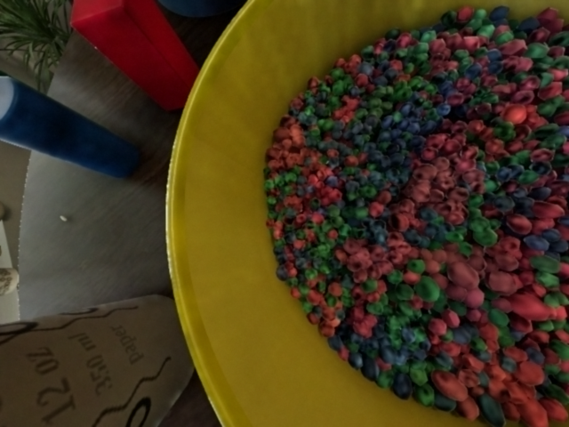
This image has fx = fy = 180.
From the viewpoint of this photo, the blue block at column 78, row 135 is 10 centimeters away.
Measured from the camera, the surface at column 363, row 70 is 8 centimeters away.
Comparing how far the surface at column 4, row 294 and the surface at column 226, row 144 are from the camera, the nearer is the surface at column 226, row 144.
Seen from the camera, the surface at column 396, row 366 lies at a depth of 6 centimeters.
The direct distance between the surface at column 334, row 93 and the blue block at column 78, row 135 works out to 14 centimeters.
In this image, the depth of the surface at column 206, row 40 is roughly 14 centimeters.
Comparing the surface at column 334, row 93 with the surface at column 188, row 42, the nearer to the camera is the surface at column 334, row 93.
